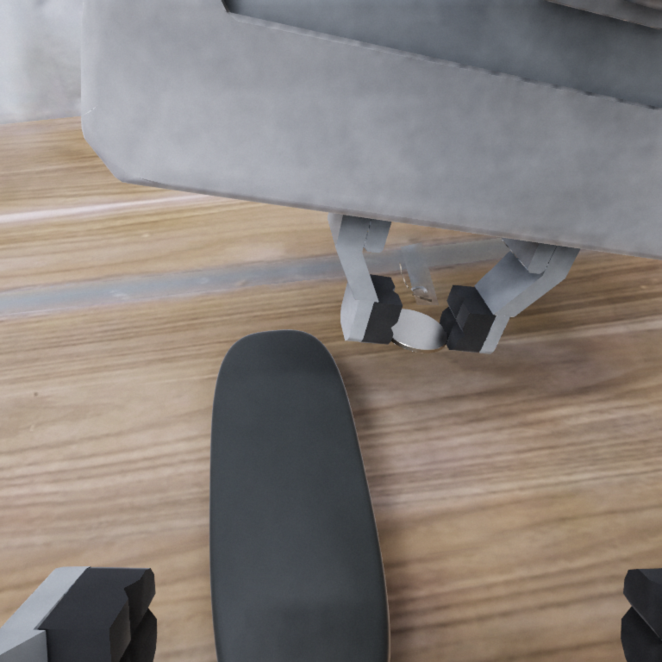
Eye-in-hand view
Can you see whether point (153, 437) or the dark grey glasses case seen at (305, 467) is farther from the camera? point (153, 437)
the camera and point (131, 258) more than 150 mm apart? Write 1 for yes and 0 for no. 1
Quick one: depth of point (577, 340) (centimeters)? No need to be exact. 27 cm
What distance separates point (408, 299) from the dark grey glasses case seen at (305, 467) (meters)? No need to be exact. 0.14 m
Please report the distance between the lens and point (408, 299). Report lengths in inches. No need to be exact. 12 in
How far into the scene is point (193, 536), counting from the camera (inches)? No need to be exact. 8 in
